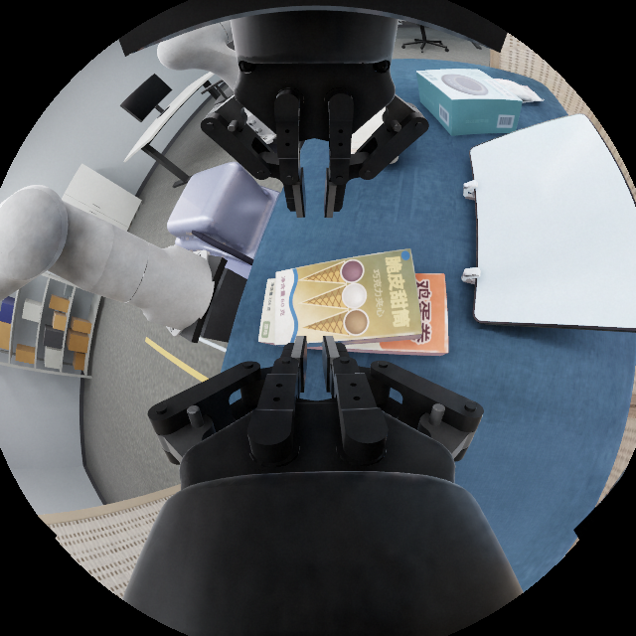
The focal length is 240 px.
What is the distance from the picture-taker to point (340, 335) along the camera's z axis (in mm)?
221

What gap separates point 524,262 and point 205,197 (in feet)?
2.006

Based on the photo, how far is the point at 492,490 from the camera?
7.48 inches

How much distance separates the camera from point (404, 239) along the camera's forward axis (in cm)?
30.7

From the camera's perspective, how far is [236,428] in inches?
2.68

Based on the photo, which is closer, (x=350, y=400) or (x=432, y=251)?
(x=350, y=400)

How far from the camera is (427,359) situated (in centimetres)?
26.6

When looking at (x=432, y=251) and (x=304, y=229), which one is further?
(x=304, y=229)

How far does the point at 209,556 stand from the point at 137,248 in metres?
0.386

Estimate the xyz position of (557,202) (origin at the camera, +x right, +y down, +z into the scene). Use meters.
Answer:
(0.266, -0.128, 0.140)

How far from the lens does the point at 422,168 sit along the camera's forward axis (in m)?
0.318

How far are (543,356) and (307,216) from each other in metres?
0.418

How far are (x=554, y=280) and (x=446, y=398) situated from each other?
0.672ft

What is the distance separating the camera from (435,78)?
0.818 feet

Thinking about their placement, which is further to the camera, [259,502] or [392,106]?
[392,106]

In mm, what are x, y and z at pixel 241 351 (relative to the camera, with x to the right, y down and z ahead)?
(-123, 54, 367)

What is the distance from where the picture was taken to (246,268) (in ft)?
2.149
